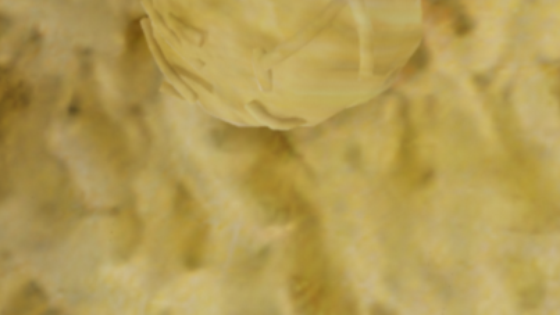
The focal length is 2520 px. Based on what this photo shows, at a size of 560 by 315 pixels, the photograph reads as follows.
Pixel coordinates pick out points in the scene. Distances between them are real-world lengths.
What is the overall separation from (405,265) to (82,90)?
64 millimetres

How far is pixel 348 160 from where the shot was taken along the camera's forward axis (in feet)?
1.33

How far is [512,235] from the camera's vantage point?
1.292 feet

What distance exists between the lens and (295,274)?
39.9 cm

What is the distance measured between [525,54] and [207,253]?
0.198ft

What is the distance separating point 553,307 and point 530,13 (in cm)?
5.1

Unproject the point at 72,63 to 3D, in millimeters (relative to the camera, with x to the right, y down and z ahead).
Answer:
(-35, -16, 422)

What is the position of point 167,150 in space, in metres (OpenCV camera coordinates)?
(-0.019, -0.001, 0.415)

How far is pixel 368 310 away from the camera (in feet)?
1.29

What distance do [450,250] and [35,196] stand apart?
0.07 metres

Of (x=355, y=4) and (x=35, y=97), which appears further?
(x=35, y=97)

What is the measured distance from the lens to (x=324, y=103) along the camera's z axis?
0.40 m

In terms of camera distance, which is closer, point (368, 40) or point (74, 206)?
point (368, 40)

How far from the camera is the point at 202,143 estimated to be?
0.41 metres

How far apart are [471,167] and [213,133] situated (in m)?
0.04

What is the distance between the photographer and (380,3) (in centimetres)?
39.2

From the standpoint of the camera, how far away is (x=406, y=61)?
0.41 m

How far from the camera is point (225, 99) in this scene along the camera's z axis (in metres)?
0.40

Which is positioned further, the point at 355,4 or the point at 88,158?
the point at 88,158

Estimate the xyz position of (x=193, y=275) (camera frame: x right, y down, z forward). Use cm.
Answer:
(-1.4, 1.9, 40.2)
